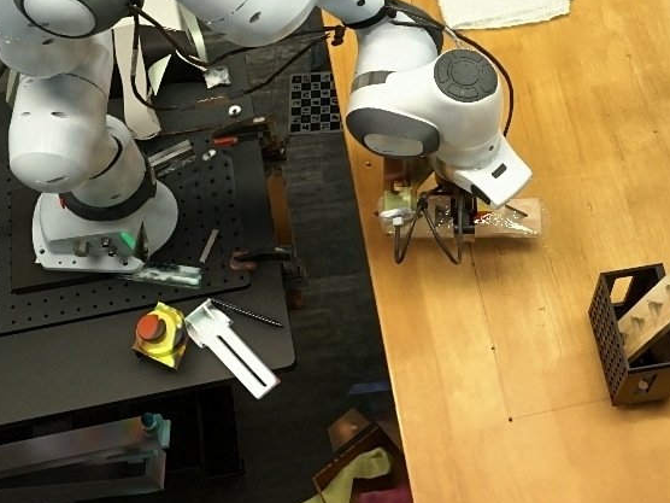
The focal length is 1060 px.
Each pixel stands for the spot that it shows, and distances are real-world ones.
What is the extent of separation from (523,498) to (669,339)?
0.27 m

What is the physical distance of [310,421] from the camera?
2315mm

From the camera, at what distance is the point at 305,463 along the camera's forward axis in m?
2.28

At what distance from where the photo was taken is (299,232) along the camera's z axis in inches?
99.02

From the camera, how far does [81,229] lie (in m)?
1.54

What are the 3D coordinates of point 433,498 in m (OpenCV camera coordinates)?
(0.126, 0.316, 1.359)

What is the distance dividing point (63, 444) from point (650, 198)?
2.852 feet

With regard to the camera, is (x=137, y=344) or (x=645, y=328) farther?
(x=137, y=344)

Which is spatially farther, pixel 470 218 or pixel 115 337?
pixel 115 337

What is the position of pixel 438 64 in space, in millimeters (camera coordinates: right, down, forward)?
(113, -205, 1162)

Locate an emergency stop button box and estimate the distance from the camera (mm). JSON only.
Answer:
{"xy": [162, 340], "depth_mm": 1508}

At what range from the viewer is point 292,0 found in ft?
3.49

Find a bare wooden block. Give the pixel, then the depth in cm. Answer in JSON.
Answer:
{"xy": [660, 303], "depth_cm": 130.1}

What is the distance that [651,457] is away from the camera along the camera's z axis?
1354 mm

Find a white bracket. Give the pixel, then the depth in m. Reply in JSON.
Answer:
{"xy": [205, 325], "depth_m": 1.588}

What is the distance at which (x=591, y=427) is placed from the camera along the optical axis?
4.522ft

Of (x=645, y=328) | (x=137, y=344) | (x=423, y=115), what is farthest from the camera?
(x=137, y=344)

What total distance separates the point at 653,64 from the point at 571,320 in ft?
1.45

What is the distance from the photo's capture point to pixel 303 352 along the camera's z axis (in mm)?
2384

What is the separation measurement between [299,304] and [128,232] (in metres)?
0.36
